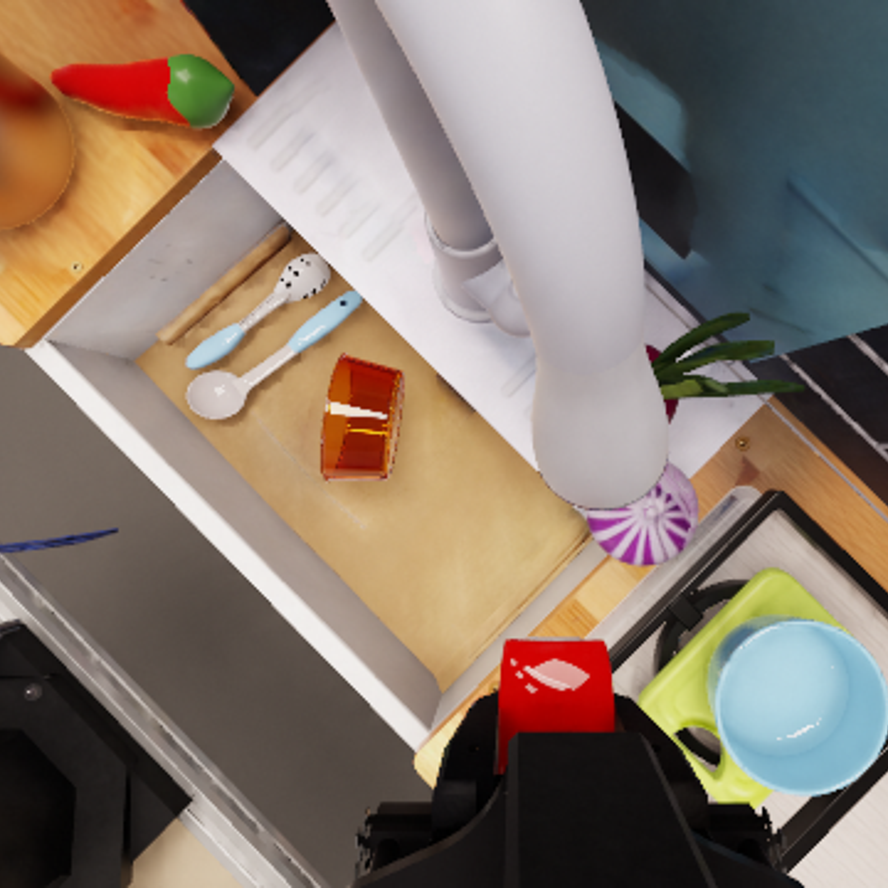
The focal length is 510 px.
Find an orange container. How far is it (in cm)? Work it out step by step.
Pixel: (358, 390)
Edges: (354, 480), (369, 360)
Size in the image = √((369 − 354)² + (480 − 360)²) = 121 px
Actual size ≈ 7.5 cm
Depth = focal length × actual size ÷ size in the image = 510 × 7.5 ÷ 121 = 31.6 cm
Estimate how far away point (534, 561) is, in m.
0.369
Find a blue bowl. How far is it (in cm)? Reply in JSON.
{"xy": [810, 733], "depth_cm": 25.3}
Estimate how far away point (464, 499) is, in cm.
37.7
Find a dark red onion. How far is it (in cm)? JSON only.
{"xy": [669, 381], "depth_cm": 21.3}
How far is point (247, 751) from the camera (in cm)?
103.1
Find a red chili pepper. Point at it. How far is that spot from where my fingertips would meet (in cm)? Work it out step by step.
Where the fingertips would meet: pixel (553, 728), depth ≈ 17.2 cm
Red chili pepper: pixel (201, 97), depth ≈ 27.3 cm
Forward = object depth − fingertip depth = 27.3 − 17.2 = 10.1 cm
Right of the fingertips ≈ -18.0 cm
Down from the fingertips ≈ -27.9 cm
Distance = √(forward² + right² + down²) = √(10.1² + (-18.0)² + (-27.9)²) = 34.7 cm
